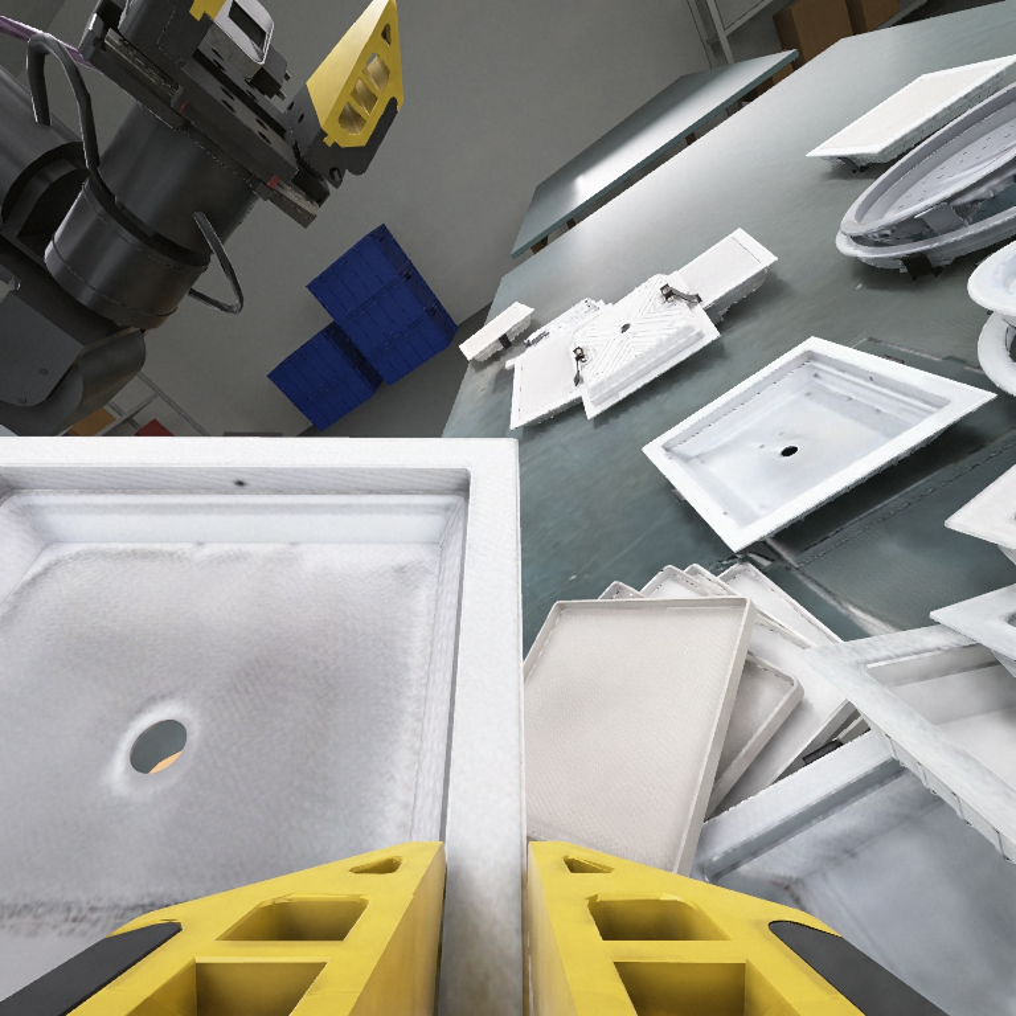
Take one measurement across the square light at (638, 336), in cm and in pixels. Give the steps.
Physical span: about 15.3 cm
Opposite edges: (573, 379), (700, 297)
Span in pixels = sqrt((700 - 573)^2 + (379 - 297)^2) = 151 px
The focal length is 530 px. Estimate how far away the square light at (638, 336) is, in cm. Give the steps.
Depth = focal length * physical span / span in pixels = 530 * 15.3 / 151 = 53.7 cm
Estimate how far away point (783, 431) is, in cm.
36.6
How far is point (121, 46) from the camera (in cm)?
19.9
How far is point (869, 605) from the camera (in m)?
0.261
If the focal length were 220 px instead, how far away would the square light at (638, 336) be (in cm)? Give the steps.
Depth = focal length * physical span / span in pixels = 220 * 15.3 / 151 = 22.3 cm
